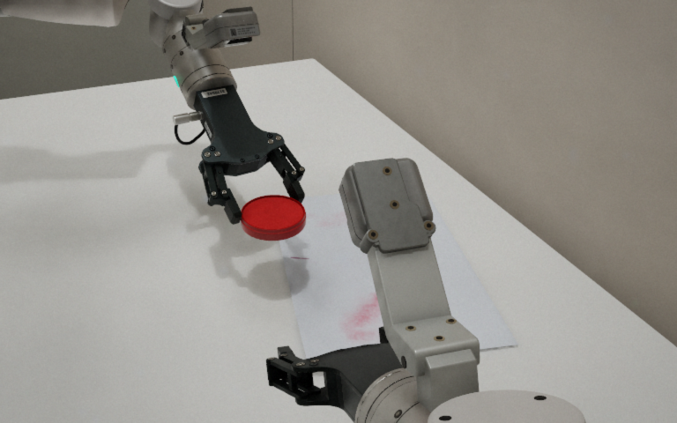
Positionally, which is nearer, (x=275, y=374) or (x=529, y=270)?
(x=275, y=374)

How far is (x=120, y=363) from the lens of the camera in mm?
614

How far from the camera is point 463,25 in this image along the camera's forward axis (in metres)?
0.86

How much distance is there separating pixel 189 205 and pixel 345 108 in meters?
0.36

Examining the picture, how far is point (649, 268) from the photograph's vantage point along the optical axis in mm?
677

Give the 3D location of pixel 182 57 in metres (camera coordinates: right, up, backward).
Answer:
(-0.166, 0.163, -0.716)

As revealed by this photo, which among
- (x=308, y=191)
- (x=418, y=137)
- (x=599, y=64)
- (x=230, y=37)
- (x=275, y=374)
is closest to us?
(x=275, y=374)

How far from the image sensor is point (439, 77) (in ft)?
3.08

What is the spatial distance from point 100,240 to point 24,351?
17.8cm

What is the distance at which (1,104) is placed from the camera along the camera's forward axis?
1073 mm

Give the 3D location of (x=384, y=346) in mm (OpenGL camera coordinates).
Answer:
(31, -90, -452)

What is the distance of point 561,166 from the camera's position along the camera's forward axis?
0.76 m

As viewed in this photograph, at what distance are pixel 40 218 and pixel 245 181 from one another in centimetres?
25.1

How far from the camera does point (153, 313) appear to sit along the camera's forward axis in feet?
2.20

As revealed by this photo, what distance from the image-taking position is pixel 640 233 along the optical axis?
67.7 cm

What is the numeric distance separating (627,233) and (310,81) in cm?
64.9

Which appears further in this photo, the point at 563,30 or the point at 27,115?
the point at 27,115

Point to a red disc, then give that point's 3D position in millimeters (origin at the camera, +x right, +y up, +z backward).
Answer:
(281, 219), at (-55, -8, -657)
